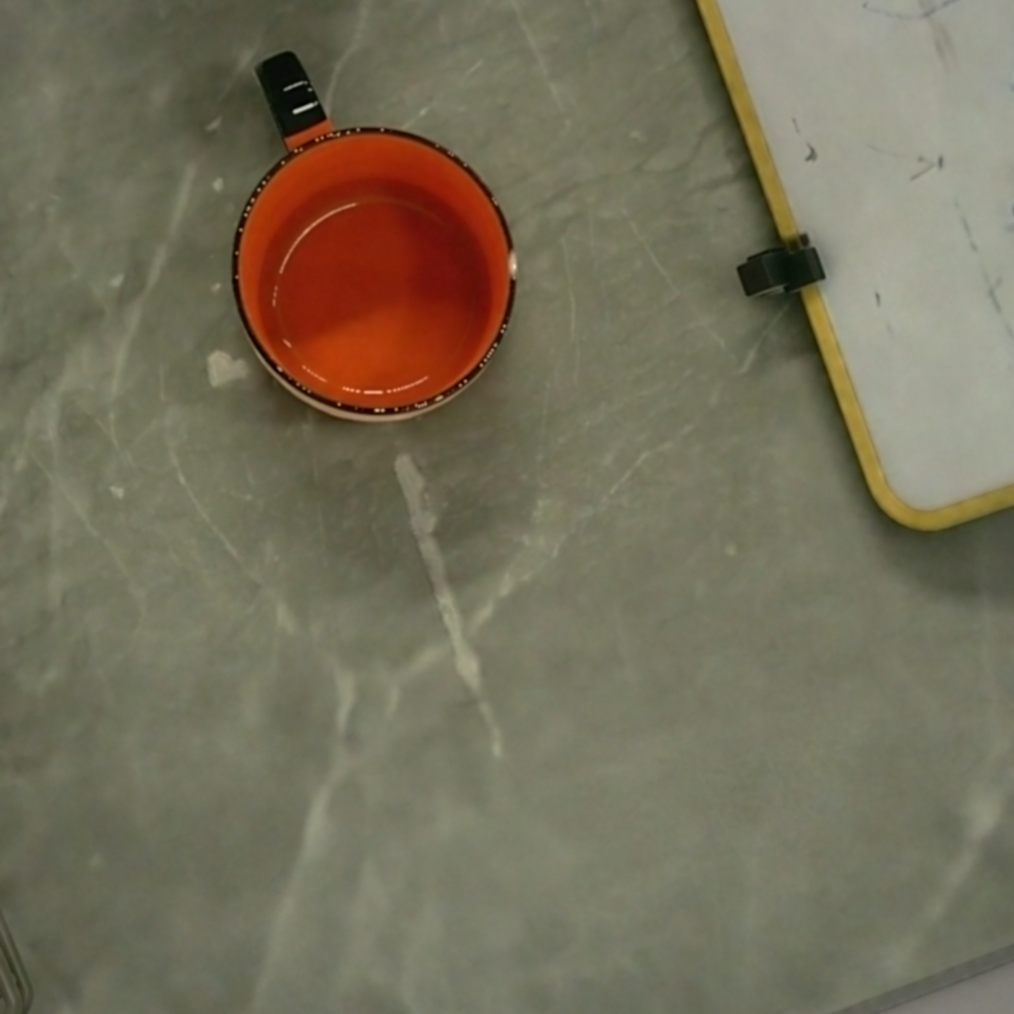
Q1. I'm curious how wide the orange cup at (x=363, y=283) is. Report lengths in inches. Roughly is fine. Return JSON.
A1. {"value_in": 3}

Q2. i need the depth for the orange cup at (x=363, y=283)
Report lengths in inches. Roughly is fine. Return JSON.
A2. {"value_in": 41}

